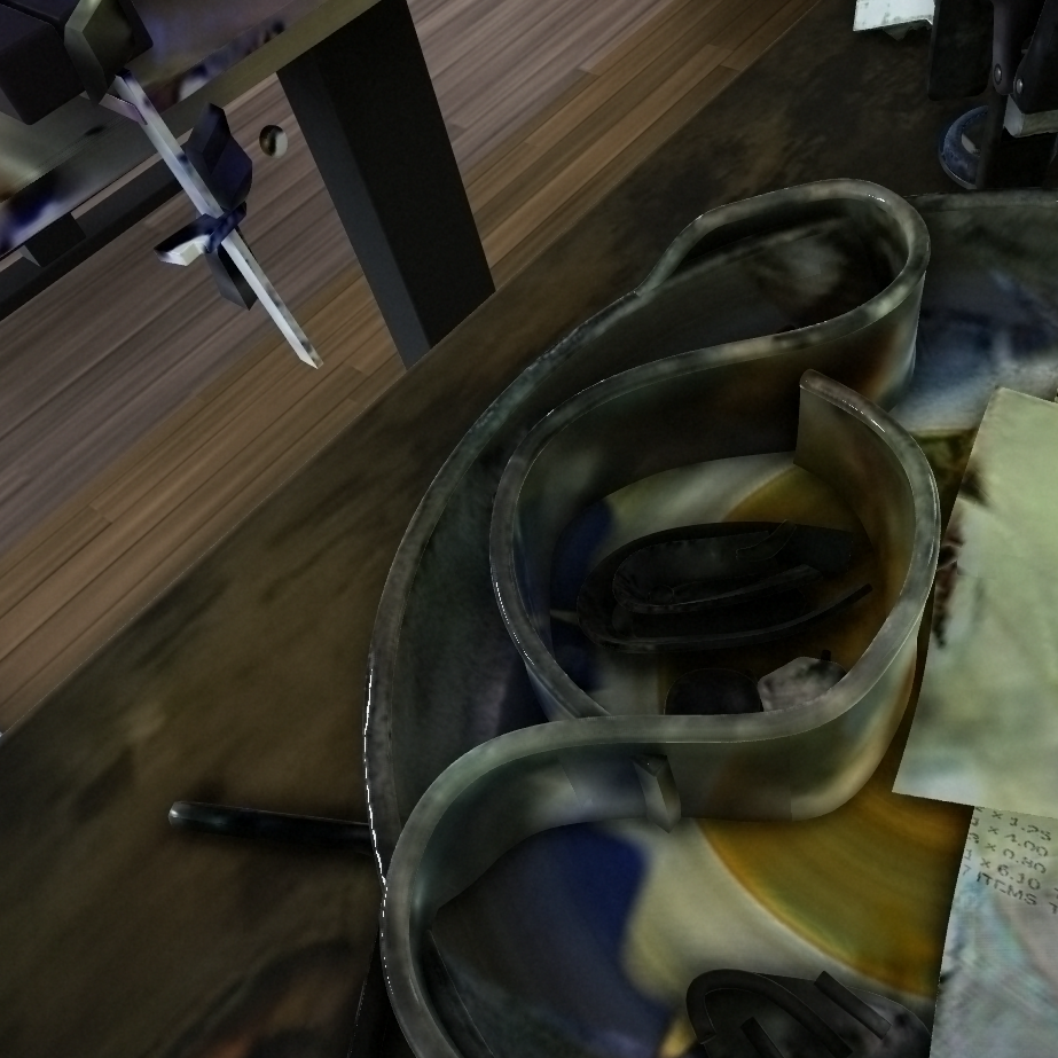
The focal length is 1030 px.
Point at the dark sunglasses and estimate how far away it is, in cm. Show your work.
Location: (665, 619)
Opposite edges: (577, 600), (846, 570)
Span in the image = √((846 − 577)² + (600 − 570)²) = 271 px
Actual span ≈ 6.9 cm
Distance from the camera = focal length × actual span / span in the image = 1030 × 6.9 / 271 = 26.2 cm
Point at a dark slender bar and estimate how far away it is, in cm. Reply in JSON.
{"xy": [289, 828], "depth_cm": 24.8}
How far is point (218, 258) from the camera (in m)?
0.66
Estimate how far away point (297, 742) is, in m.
0.27
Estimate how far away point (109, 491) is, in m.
1.39
